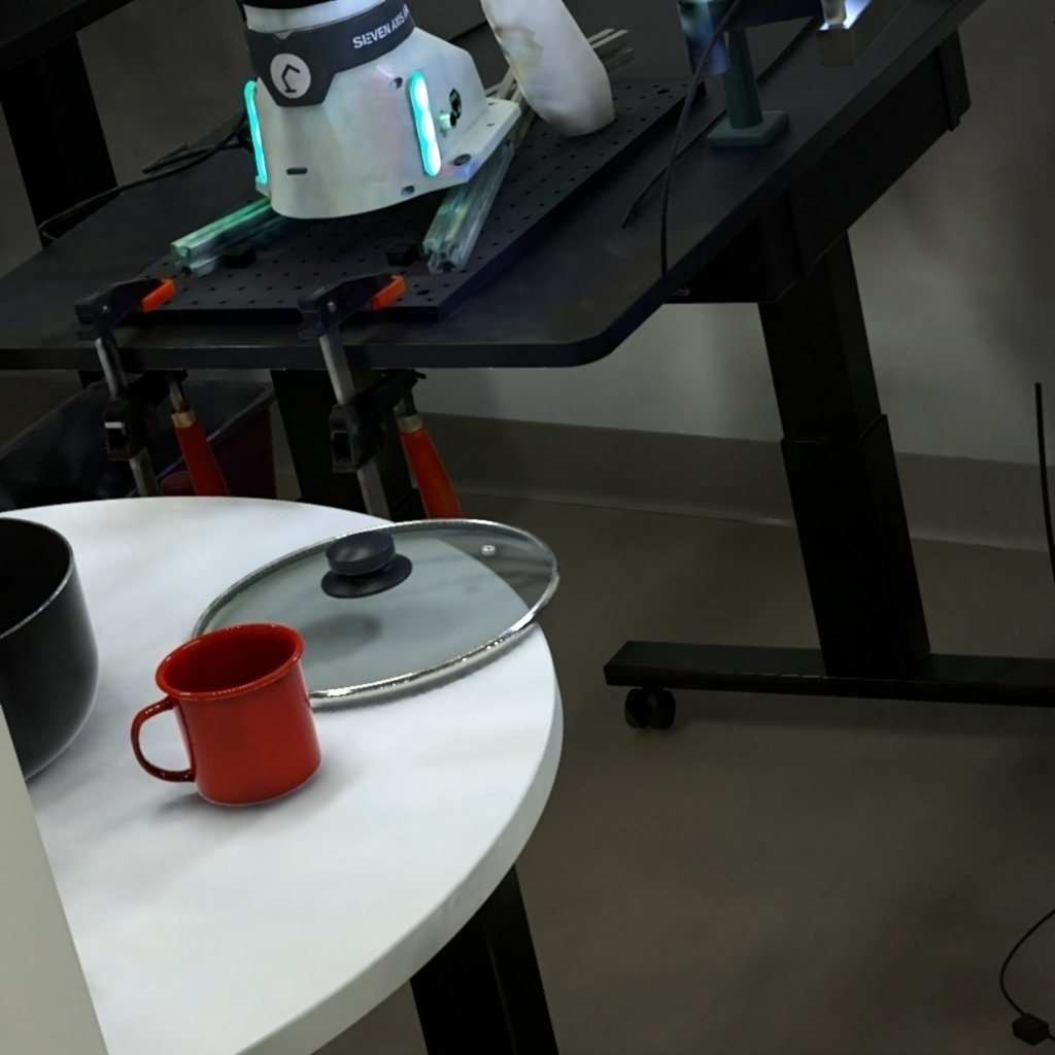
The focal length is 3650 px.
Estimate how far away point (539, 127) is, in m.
2.912
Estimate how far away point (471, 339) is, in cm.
254.4
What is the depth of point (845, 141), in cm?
303.2
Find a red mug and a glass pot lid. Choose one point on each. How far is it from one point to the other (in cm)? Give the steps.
Red mug: at (237, 684), depth ≈ 224.4 cm
Glass pot lid: at (439, 622), depth ≈ 232.0 cm
Offset across the image ≈ 12.7 cm
Depth offset = 232.0 − 224.4 = 7.6 cm
Distance = √(offset across the image² + depth offset²) = √(12.7² + 7.6²) = 14.8 cm
